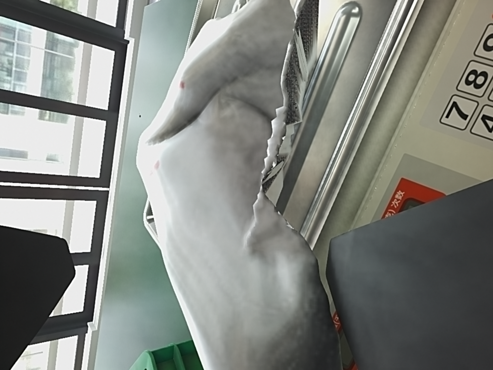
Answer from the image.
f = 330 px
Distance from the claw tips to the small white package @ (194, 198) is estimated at 69 millimeters.
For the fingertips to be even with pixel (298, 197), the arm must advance 141 millimeters.
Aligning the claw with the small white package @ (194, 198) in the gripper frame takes 12 millimeters left and 20 millimeters down.
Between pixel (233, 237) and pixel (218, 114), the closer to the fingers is pixel (233, 237).
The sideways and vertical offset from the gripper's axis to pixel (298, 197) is 49 millimeters right and 63 millimeters down.
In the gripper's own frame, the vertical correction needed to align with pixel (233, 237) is 12 millimeters down.
